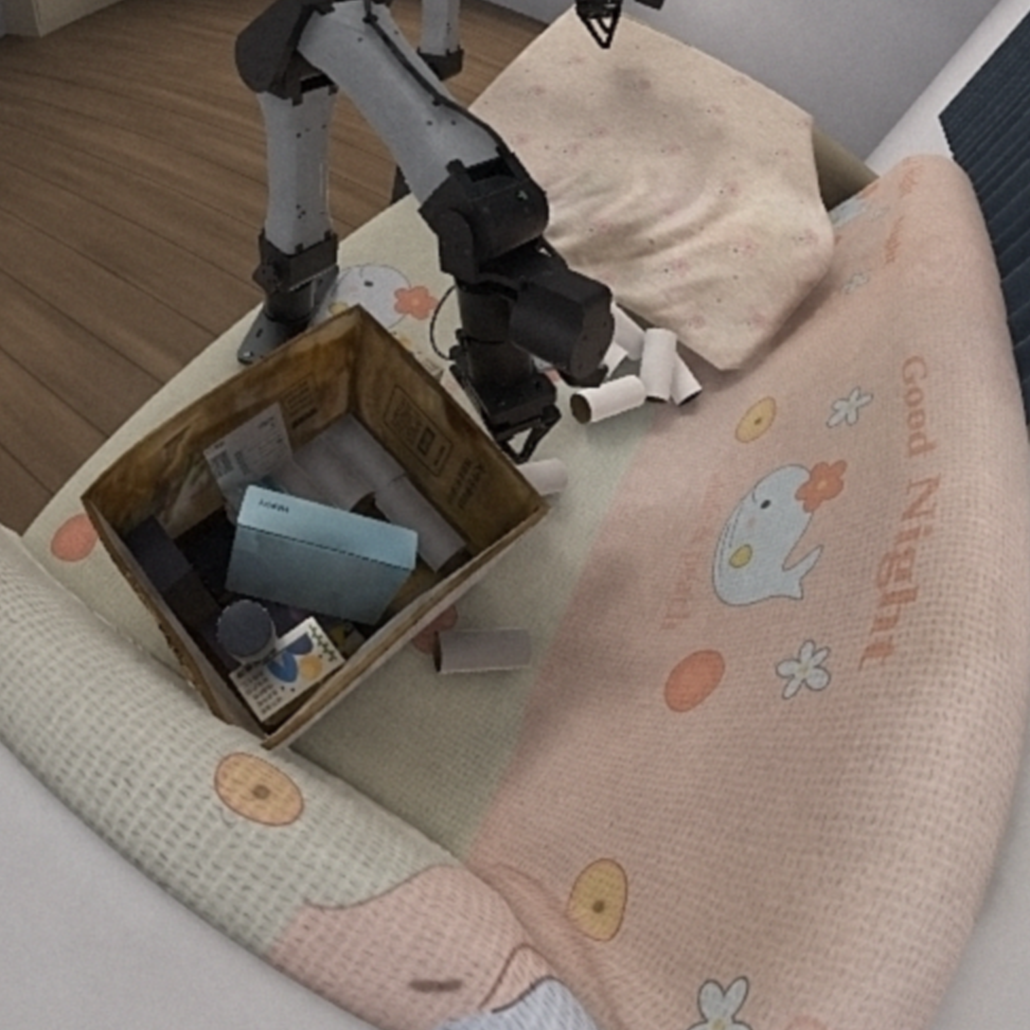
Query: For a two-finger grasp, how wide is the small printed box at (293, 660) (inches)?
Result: 1.9 in wide.
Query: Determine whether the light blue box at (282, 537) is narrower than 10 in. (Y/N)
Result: Y
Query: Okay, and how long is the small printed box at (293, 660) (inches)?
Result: Approximately 3.3 in.
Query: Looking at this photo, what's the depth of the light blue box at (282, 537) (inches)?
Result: Looks like 18.3 in.
